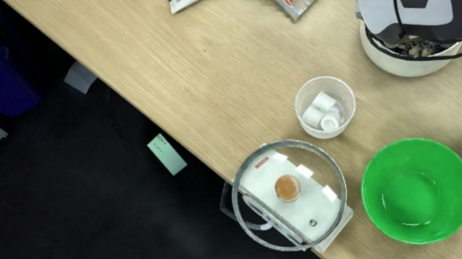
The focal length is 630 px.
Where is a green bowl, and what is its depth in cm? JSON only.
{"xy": [403, 182], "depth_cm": 97.7}
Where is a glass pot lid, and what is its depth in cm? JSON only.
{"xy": [266, 198], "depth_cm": 91.7}
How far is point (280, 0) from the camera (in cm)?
105.4
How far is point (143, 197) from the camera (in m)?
1.803
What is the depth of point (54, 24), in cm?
111.9
